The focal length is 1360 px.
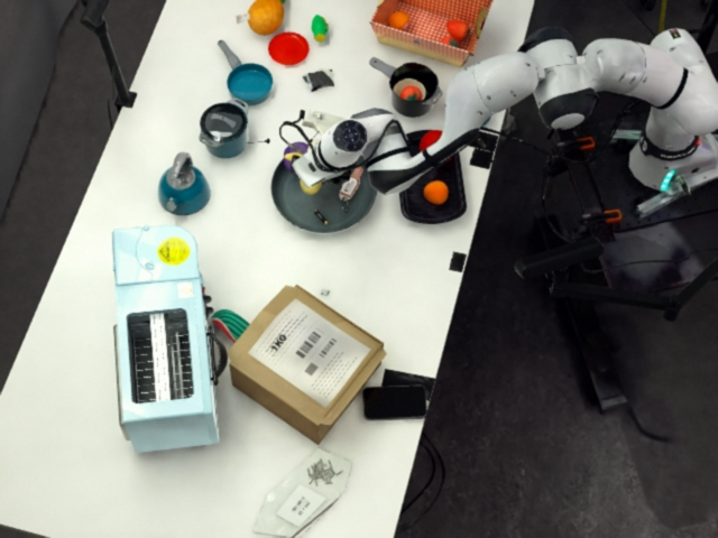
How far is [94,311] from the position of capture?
308.7 centimetres

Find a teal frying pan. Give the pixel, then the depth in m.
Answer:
(242, 87), 3.372 m

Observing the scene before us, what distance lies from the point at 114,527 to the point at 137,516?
51 millimetres

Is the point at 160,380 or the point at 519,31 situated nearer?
the point at 160,380

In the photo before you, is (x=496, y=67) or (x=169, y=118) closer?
(x=496, y=67)

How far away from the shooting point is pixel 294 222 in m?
3.186

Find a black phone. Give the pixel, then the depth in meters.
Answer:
[379,399], 2.978 meters

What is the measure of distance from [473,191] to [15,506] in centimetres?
126.5

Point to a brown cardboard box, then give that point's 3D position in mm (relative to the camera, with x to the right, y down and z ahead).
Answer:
[311, 378], at (-101, 232, 2892)

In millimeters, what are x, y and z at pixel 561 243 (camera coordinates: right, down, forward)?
(588, -73, 3960)

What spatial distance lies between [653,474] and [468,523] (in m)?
0.529

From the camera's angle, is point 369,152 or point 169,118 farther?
point 169,118

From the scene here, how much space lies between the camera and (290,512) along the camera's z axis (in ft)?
9.392

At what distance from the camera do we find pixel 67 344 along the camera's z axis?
3.048m

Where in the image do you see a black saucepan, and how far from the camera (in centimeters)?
(425, 74), 333.3 centimeters

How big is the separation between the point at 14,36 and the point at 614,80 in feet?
6.191

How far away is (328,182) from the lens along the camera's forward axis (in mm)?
3101

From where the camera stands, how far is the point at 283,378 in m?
2.892

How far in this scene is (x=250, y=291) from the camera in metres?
3.112

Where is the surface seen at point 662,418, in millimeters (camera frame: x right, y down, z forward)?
(844, 417, 3793)

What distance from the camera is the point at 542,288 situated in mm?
3980
